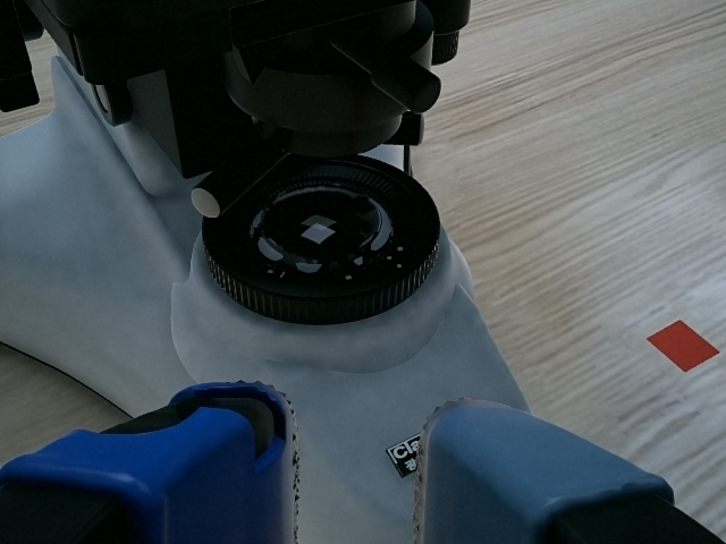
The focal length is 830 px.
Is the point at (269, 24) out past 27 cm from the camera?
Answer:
no
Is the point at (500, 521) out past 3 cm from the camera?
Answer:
yes
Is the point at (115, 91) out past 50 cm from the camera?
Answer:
no
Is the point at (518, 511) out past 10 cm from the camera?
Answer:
no
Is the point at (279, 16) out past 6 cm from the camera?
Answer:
yes
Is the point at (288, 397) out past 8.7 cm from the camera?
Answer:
yes
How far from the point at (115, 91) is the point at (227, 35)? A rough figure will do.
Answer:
roughly 14 cm
